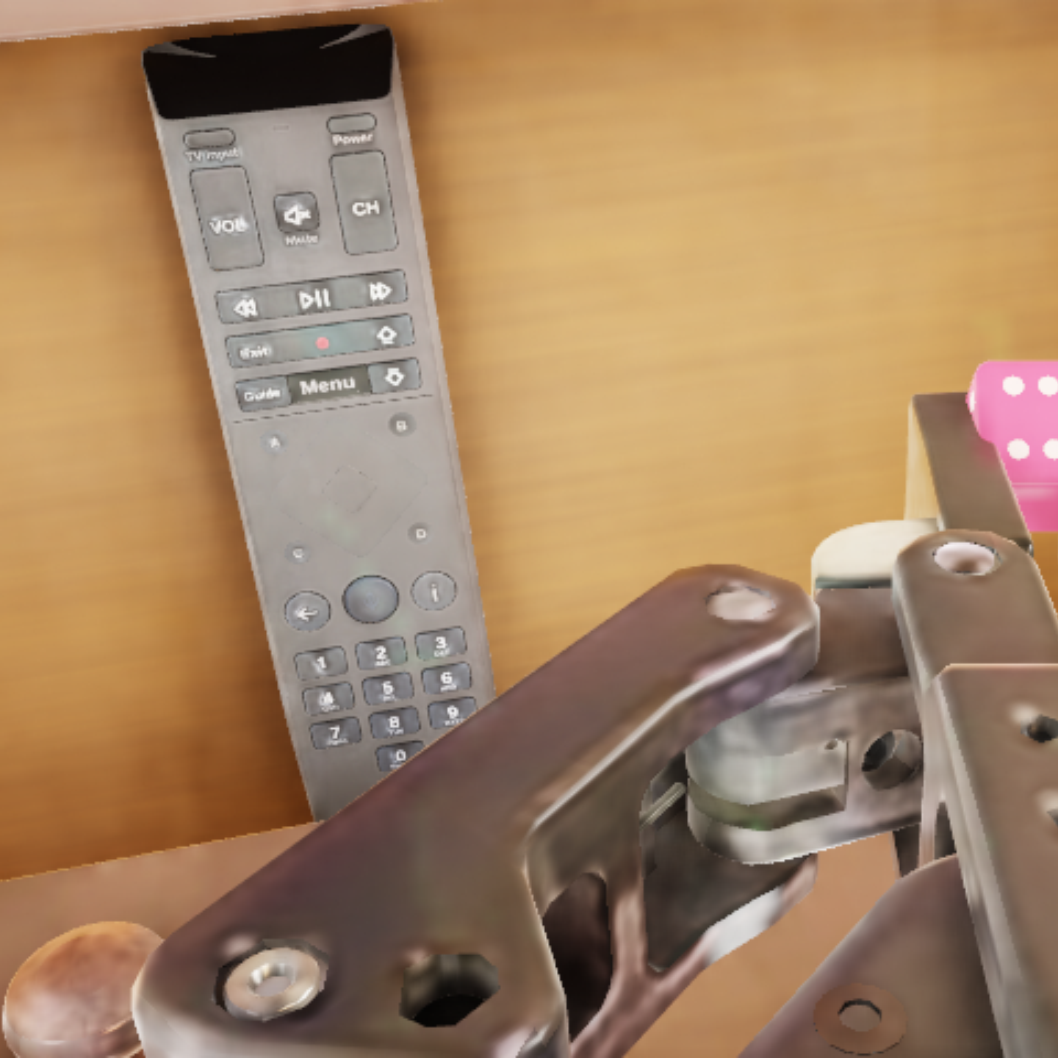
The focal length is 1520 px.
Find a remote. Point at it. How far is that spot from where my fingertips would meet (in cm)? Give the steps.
Where the fingertips would meet: at (1017, 471), depth ≈ 16.7 cm
Remote: at (320, 382), depth ≈ 30.3 cm
Ahead = object depth - fingertip depth = 30.3 - 16.7 = 13.6 cm
Right of the fingertips ≈ -11.2 cm
Down from the fingertips ≈ -2.3 cm
Straight-line distance = √(ahead² + right² + down²) = √(13.6² + (-11.2)² + (-2.3)²) = 17.8 cm
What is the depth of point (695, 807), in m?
0.123
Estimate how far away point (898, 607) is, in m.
0.120
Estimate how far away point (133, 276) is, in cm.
30.4
